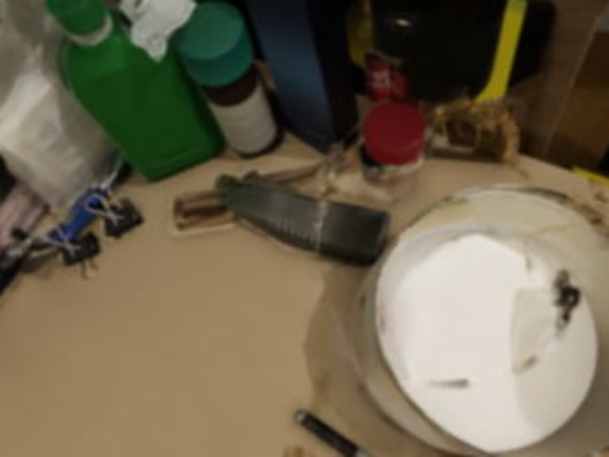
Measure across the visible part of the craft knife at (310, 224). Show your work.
Actual span ≈ 15.7 cm
Opposite edges: (176, 202), (385, 237)
Span in pixels = √((385 - 176)² + (237 - 202)²) = 212 px
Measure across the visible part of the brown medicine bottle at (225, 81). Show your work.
Actual span ≈ 3.8 cm
Opposite edges: (203, 93), (255, 67)
Span in pixels = √((255 - 203)² + (93 - 67)²) = 58 px
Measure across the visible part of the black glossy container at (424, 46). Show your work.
Actual span ≈ 7.7 cm
Opposite edges: (372, 36), (494, 61)
Span in pixels = √((494 - 372)² + (61 - 36)²) = 125 px
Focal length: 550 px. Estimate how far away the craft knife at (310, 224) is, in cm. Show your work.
Depth = focal length × actual span / span in pixels = 550 × 15.7 / 212 = 40.7 cm
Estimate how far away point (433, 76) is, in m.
0.330
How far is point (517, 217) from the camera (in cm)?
34.1
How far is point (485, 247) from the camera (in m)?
0.359
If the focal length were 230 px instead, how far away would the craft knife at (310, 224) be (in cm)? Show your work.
Depth = focal length × actual span / span in pixels = 230 × 15.7 / 212 = 17.0 cm
